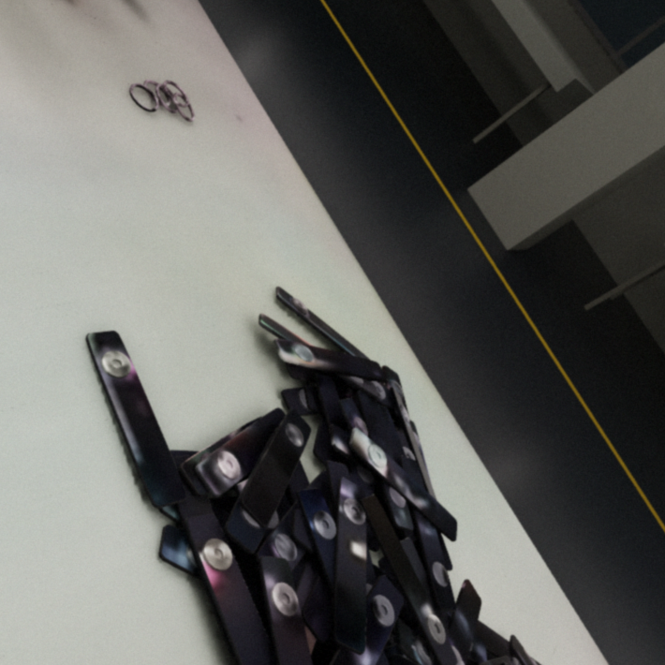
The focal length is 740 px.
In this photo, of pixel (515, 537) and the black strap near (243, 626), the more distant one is pixel (515, 537).
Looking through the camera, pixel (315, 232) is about 63 centimetres away.
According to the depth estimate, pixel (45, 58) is 46 centimetres from the camera.
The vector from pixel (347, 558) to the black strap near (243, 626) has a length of 7 centimetres.
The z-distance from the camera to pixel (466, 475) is 60 centimetres.
